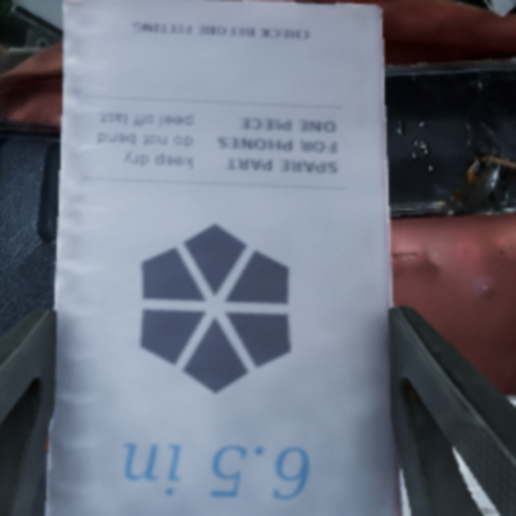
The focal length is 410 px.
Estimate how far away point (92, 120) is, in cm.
10.3
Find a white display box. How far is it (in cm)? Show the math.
Pixel: (243, 168)
Opposite edges: (56, 344), (390, 344)
Apparent size = 390 − 56 = 334 px
Real size ≈ 7.9 cm
Depth = focal length × real size ÷ apparent size = 410 × 7.9 ÷ 334 = 9.7 cm
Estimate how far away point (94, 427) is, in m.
0.097
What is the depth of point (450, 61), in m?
0.238
